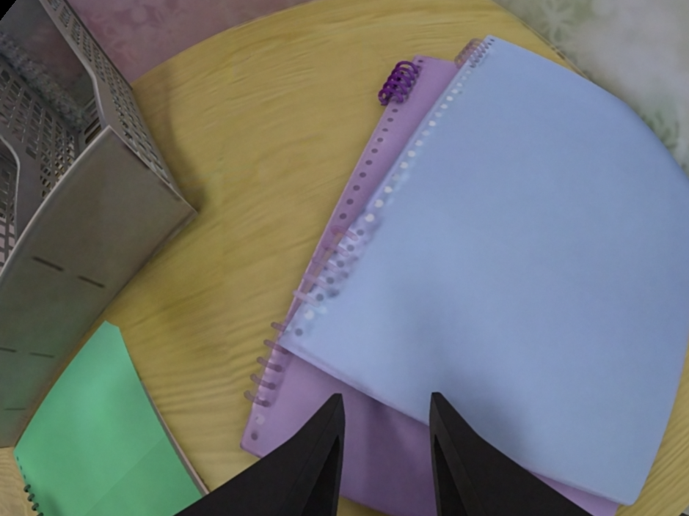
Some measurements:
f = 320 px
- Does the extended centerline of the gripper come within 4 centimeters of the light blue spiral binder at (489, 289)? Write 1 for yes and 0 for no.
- 0
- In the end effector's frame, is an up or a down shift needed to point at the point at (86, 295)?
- up
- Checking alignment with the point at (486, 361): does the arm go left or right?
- right
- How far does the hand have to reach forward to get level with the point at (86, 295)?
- about 4 centimeters
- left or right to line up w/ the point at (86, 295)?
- left
